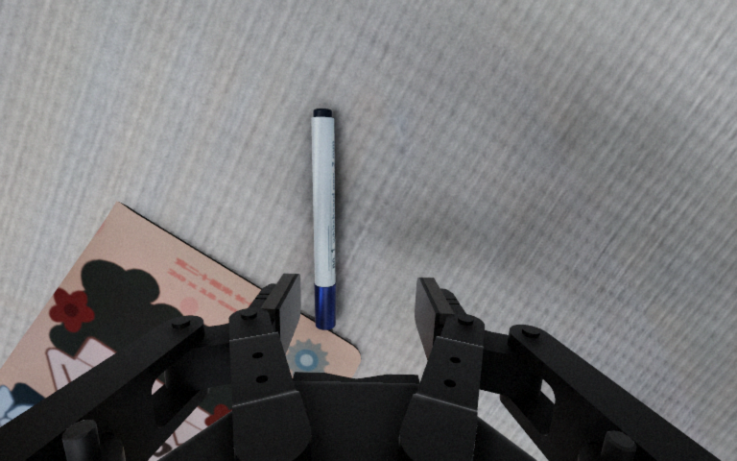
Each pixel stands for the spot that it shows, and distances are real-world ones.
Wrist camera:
**Question:** how far between the point at <687, 422> and the point at <6, 295>
No need to be exact.
**Answer:** Around 52 cm

**Question:** Taking 22 cm as the threshold, is the point at <687, 422> beyond it from the camera? True or false?
**Answer:** True

**Question:** Distance between the point at <545, 171> and the point at <164, 277> please
No need to be exact.
**Answer:** Around 27 cm

**Question:** how far away is the point at <545, 171> from the camera in this shot
No need to be exact.
**Answer:** Around 23 cm

